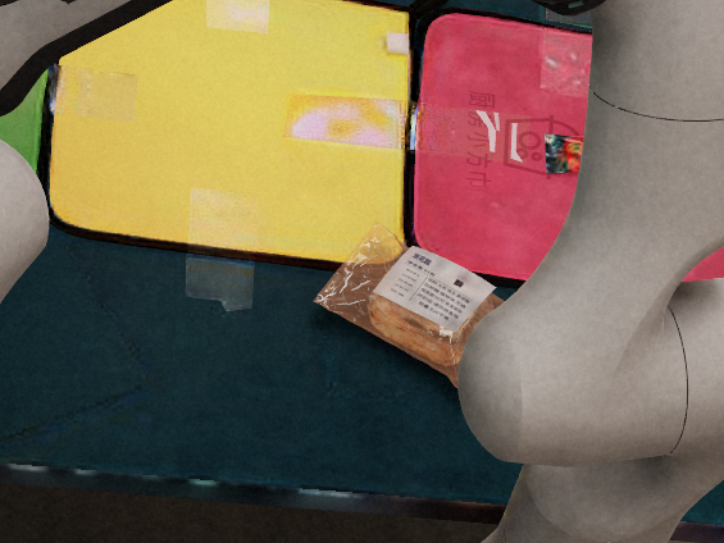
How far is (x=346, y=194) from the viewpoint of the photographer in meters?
2.55

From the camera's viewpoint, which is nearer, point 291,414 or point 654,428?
point 654,428

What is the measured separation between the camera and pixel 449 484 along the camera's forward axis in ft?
7.86

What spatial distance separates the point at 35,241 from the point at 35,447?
365mm

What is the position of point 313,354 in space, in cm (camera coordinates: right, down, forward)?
(-3.7, 6.3, 244.6)

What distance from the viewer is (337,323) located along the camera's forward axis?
2.47 meters

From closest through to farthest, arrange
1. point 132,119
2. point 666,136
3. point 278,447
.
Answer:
1. point 666,136
2. point 278,447
3. point 132,119

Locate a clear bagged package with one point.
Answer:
[396,279]

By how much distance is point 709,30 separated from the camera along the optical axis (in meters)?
1.91

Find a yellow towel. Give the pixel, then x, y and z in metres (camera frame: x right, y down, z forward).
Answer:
(262,110), at (-0.081, -0.130, 2.586)

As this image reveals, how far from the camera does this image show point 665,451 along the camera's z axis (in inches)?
80.06

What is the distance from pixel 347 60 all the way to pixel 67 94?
239mm

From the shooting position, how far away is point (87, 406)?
93.57 inches

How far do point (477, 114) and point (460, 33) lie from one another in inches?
3.50

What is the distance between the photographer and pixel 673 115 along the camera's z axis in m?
1.92

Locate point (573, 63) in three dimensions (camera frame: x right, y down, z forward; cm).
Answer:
(17.7, -17.4, 268.3)

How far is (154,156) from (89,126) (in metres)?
0.06

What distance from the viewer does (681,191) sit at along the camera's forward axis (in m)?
1.94

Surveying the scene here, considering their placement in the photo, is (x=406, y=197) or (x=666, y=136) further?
(x=406, y=197)
